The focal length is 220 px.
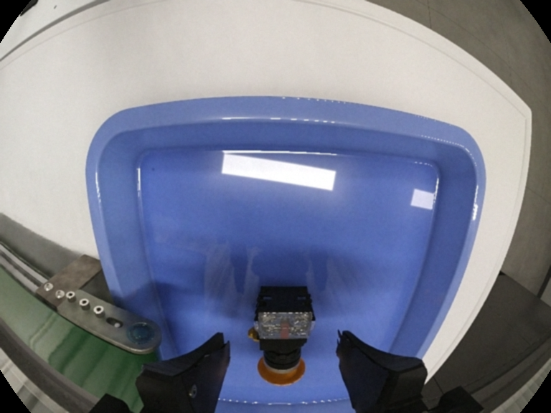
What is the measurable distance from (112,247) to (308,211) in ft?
0.411

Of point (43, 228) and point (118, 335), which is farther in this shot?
point (43, 228)

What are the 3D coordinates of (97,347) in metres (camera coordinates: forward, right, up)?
(0.085, -0.111, -0.088)

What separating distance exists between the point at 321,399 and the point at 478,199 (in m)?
0.262

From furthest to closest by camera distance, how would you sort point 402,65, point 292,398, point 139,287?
point 292,398 → point 139,287 → point 402,65

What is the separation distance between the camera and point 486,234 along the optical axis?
0.141 meters

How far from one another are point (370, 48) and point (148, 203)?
179mm

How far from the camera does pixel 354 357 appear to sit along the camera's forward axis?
87 mm

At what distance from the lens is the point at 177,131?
9.8cm

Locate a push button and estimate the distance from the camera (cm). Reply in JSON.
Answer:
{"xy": [280, 330], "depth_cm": 11.9}

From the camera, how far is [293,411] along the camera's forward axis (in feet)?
0.586

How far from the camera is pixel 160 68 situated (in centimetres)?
11.2

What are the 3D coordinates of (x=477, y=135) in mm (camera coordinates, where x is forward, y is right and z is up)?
(120, 165, 58)

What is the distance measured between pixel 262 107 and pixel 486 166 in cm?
19.0

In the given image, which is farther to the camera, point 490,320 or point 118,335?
point 490,320

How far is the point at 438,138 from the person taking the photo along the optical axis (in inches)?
3.59

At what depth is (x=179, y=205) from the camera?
5.14 inches

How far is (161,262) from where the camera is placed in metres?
0.141
